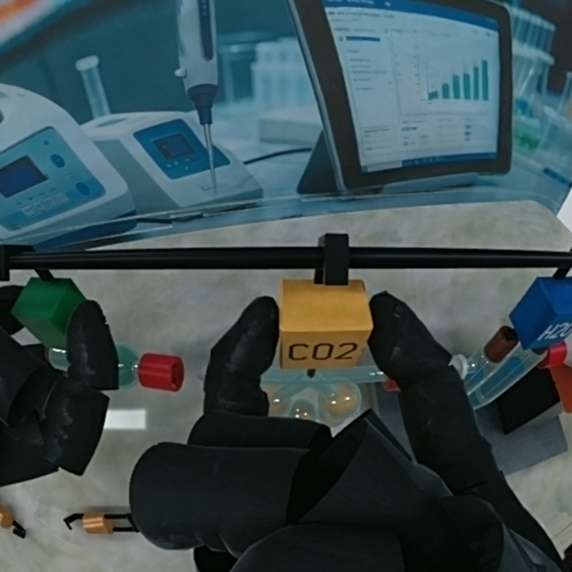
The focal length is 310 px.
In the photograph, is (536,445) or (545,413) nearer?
(545,413)

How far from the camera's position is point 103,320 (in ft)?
0.330

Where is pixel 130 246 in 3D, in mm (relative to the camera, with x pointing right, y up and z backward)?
(-225, 54, -412)

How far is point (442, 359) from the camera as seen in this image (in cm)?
8.9

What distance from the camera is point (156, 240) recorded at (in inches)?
16.55

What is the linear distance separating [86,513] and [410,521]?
281 millimetres

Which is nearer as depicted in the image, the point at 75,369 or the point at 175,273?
the point at 75,369

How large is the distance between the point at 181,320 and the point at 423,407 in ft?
0.959

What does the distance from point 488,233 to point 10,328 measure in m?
0.561

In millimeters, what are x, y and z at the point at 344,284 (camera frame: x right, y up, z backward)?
(14, 0, -76)

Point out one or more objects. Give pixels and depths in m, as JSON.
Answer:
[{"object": "weight", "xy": [100, 520], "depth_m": 0.170}]

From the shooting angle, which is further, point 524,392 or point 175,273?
point 175,273

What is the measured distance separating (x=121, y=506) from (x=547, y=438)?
0.392m

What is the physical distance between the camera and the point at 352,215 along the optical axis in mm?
450

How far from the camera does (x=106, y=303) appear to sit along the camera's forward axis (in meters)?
0.344

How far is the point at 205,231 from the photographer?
430 millimetres

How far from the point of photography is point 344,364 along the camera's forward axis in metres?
0.107

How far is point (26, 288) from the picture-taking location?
100 millimetres
